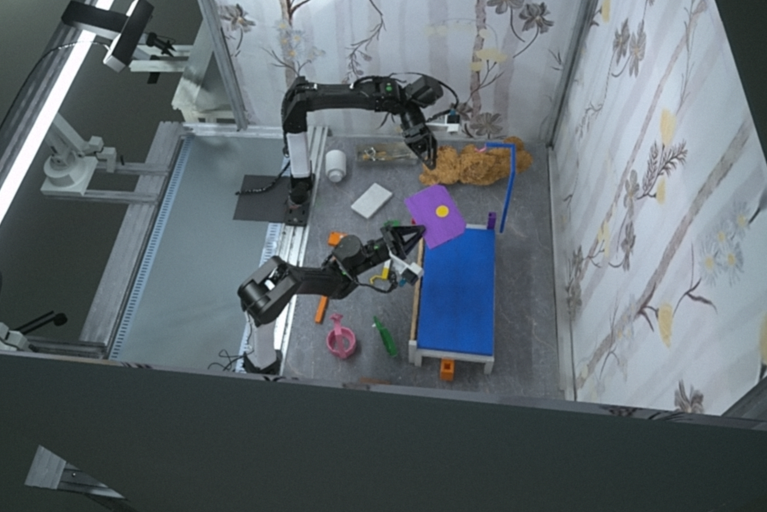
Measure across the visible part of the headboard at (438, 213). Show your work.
Real span: about 10.3 cm
Edges: (417, 225), (455, 205)
Span in the image = sqrt((455 - 417)^2 + (225 - 205)^2) = 43 px
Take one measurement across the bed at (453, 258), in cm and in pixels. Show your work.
Real span: about 20.5 cm
Edges: (418, 254), (495, 263)
Span in the image = sqrt((495 - 418)^2 + (263 - 254)^2) = 78 px
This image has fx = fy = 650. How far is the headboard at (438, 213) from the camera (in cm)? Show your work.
Distance = focal length * real span / span in the image = 650 * 10.3 / 43 = 155.7 cm
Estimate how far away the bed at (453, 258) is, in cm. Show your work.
Distance = focal length * real span / span in the image = 650 * 20.5 / 78 = 170.8 cm
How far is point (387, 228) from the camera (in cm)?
157.5
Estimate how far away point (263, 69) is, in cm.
205.1
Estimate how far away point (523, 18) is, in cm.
175.5
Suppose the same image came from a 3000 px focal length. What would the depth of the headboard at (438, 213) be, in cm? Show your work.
Distance = focal length * real span / span in the image = 3000 * 10.3 / 43 = 718.6 cm
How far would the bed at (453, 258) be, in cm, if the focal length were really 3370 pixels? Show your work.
Distance = focal length * real span / span in the image = 3370 * 20.5 / 78 = 885.7 cm
